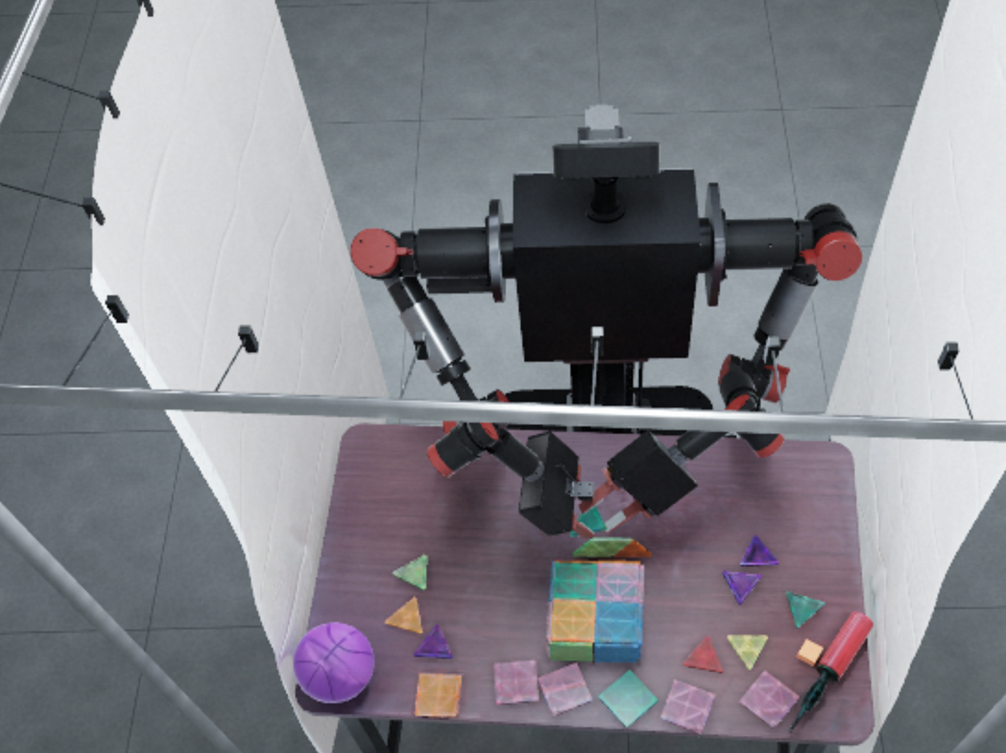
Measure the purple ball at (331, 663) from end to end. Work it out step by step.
Actual size ≈ 13.1 cm
Opposite edges: (304, 691), (361, 635)
Apparent size = √((361 − 304)² + (691 − 635)²) = 80 px
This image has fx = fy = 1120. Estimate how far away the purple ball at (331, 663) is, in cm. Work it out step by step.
Distance from the camera = focal length × actual size ÷ apparent size = 1120 × 13.1 ÷ 80 = 183.4 cm
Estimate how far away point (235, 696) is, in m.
2.737
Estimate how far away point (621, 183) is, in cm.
179.2
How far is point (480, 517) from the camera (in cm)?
212.5
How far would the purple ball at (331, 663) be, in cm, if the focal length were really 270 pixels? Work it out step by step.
Distance from the camera = focal length × actual size ÷ apparent size = 270 × 13.1 ÷ 80 = 44.2 cm
